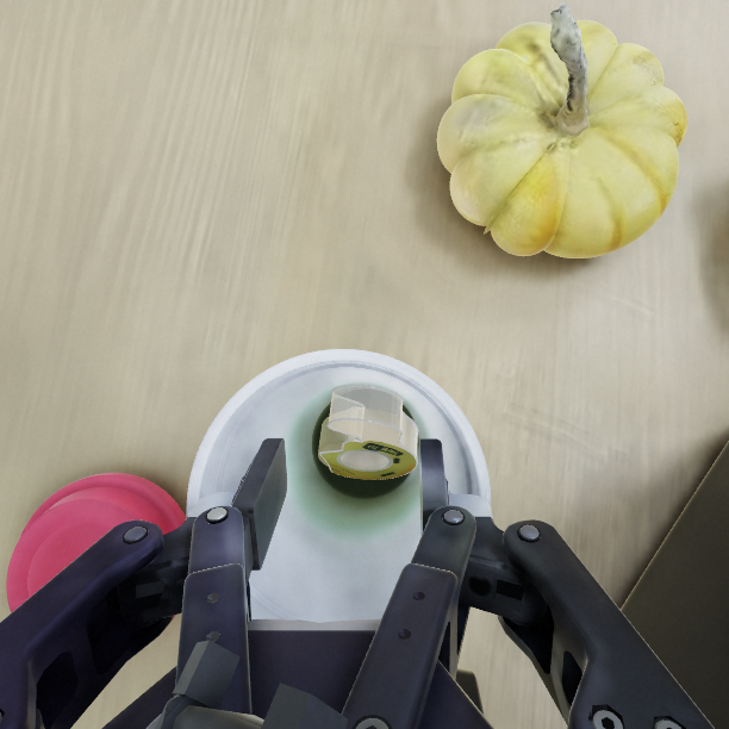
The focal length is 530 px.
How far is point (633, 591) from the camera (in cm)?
29.5
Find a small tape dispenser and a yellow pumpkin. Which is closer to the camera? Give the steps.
Small tape dispenser: pixel (377, 436), depth ≈ 25.4 cm
Yellow pumpkin: pixel (534, 148), depth ≈ 28.1 cm
Comparison: 25.4 < 28.1
Closer: small tape dispenser
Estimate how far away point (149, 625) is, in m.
0.131
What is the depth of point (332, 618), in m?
0.169
